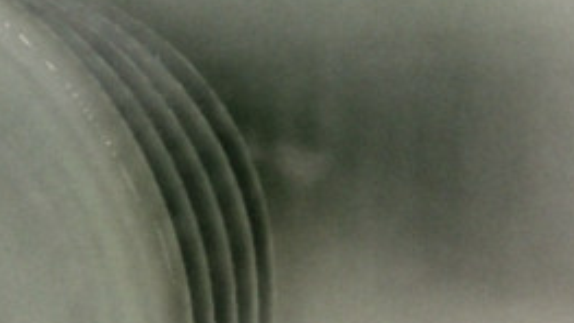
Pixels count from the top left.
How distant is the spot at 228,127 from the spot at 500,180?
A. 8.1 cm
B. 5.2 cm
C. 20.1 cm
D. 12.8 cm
B
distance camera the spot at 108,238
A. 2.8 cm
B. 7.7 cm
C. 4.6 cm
B
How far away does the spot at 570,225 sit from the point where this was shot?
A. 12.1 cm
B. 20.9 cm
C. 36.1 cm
A
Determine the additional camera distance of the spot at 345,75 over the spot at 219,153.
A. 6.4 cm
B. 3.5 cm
B
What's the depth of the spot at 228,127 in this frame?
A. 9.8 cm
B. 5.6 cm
A
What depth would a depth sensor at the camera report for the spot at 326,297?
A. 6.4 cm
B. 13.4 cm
B
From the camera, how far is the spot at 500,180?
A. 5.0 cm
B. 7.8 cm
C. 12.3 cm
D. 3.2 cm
C
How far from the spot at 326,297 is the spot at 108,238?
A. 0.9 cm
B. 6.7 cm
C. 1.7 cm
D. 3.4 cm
B
